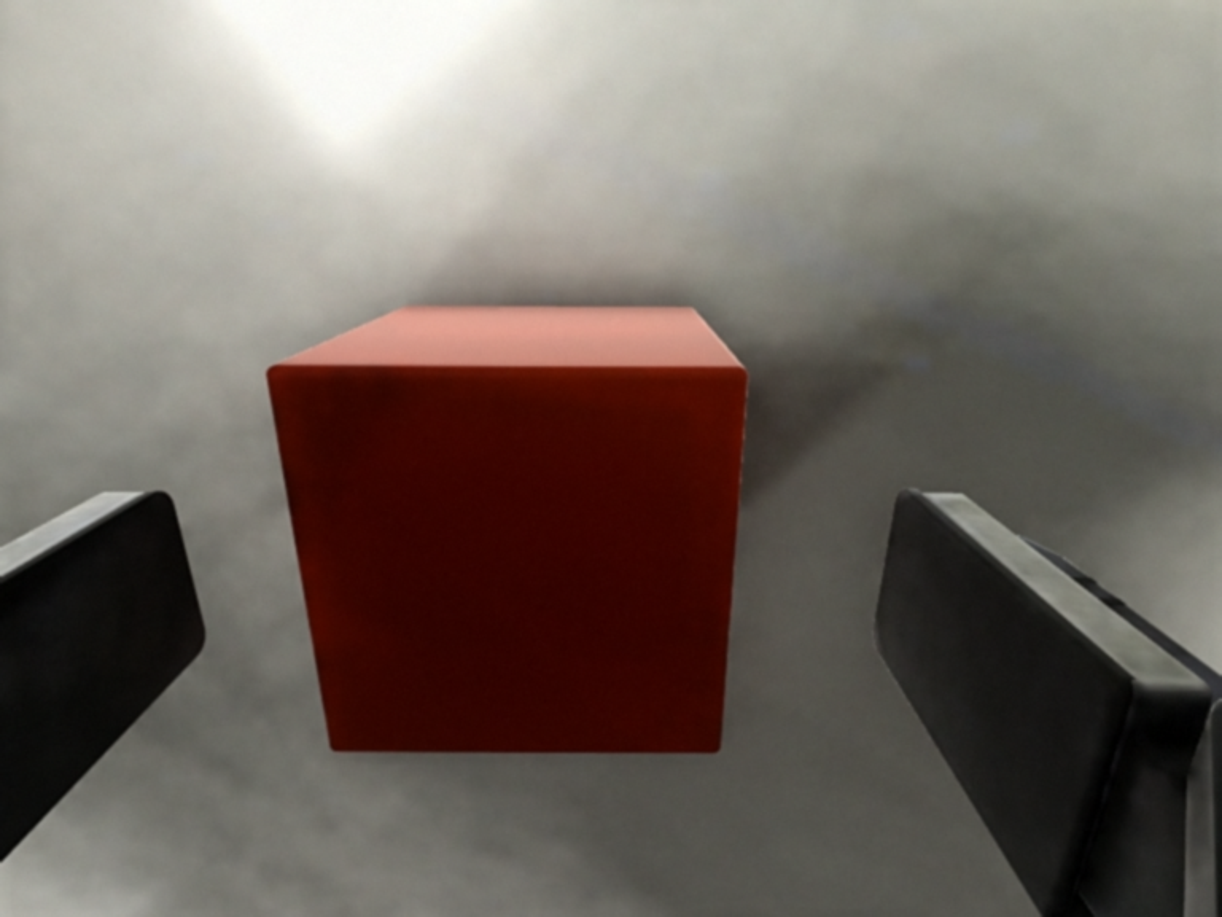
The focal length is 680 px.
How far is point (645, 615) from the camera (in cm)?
7.8
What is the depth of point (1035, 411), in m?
0.121
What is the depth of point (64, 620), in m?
0.063
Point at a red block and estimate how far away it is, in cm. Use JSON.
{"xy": [530, 457], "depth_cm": 7.1}
